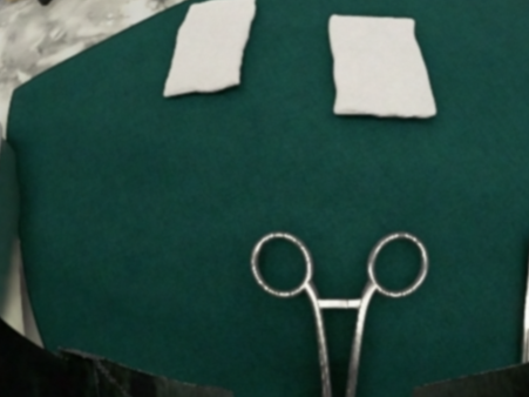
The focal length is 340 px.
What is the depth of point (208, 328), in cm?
11.6
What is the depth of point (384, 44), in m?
0.175
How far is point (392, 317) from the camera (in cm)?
11.5
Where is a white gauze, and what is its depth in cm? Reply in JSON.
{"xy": [392, 62], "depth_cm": 16.8}
